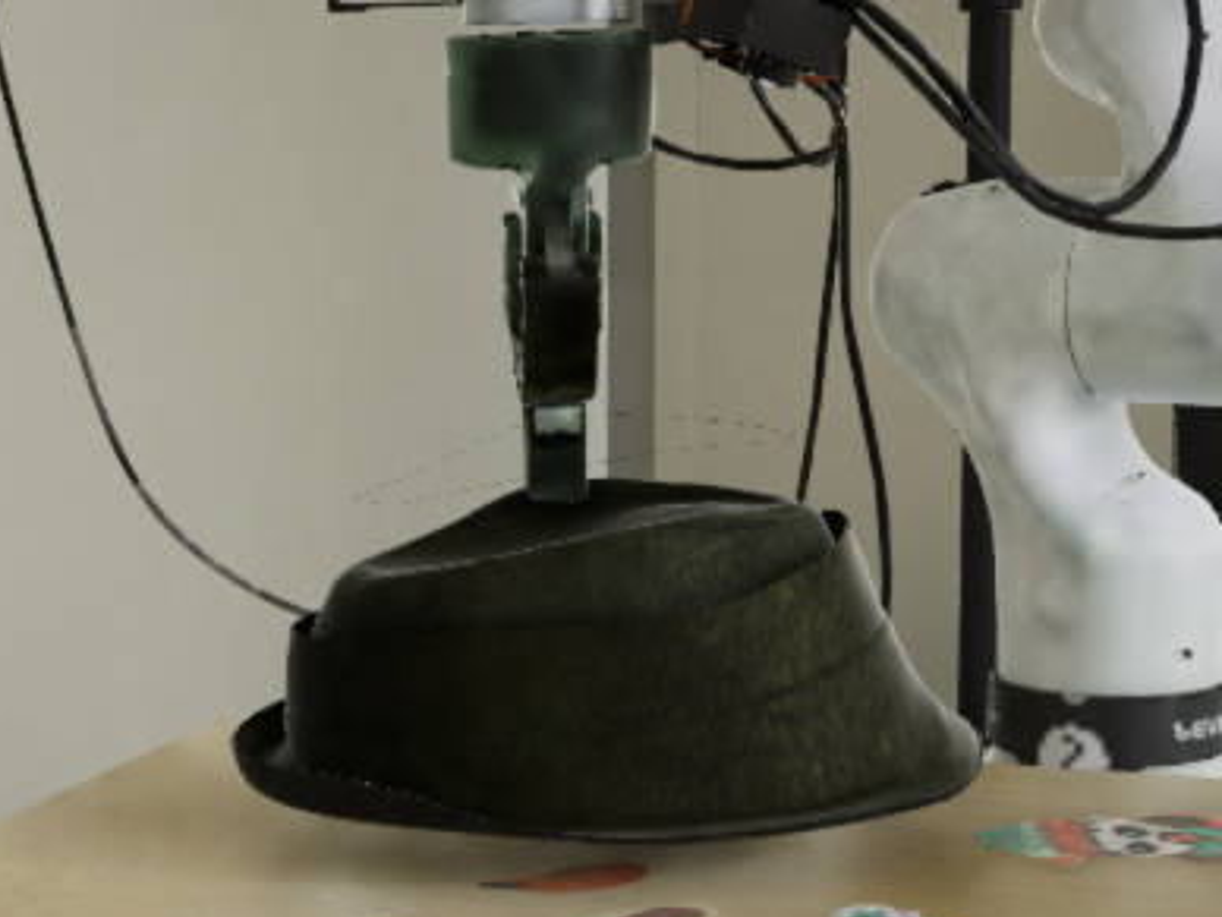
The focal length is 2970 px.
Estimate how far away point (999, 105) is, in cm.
210.4
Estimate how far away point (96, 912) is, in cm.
100.9
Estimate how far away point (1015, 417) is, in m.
1.458
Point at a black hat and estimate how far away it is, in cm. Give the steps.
Pixel: (480, 726)
Opposite edges: (287, 660), (906, 660)
Size in pixels = 906 - 287 = 619 px
Physical size: about 22.2 cm
Depth = focal length * physical size / size in pixels = 2970 * 22.2 / 619 = 106.5 cm
